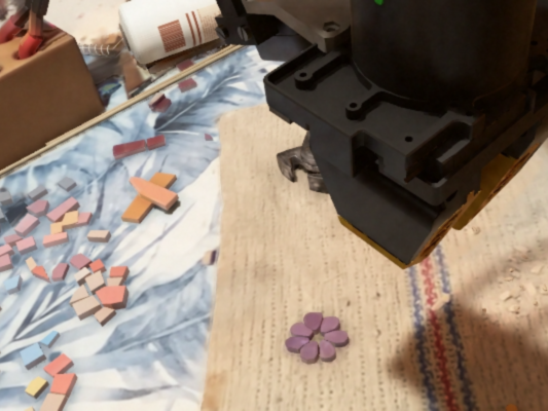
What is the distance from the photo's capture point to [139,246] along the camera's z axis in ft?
1.903

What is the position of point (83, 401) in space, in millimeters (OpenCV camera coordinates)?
(-118, 122, 484)

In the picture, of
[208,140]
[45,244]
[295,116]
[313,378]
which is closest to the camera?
[295,116]

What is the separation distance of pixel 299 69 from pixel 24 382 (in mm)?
340

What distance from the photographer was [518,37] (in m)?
0.226

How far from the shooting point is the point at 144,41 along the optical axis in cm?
73.0

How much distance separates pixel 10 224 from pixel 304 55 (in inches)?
17.07

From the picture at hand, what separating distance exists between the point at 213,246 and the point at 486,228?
0.193 metres

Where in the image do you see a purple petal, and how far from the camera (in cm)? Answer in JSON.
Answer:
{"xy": [307, 358], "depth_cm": 46.2}

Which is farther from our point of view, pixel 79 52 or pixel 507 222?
pixel 79 52

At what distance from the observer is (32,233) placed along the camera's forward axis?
24.32 inches

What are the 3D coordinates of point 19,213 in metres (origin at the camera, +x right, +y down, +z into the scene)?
(-0.207, 0.006, 0.633)

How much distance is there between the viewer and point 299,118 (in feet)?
0.803

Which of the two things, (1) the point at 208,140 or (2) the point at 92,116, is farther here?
(2) the point at 92,116

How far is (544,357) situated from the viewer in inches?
17.06

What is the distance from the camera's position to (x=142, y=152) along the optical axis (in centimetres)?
66.9

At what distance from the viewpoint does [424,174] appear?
243 mm

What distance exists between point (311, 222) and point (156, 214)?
0.127m
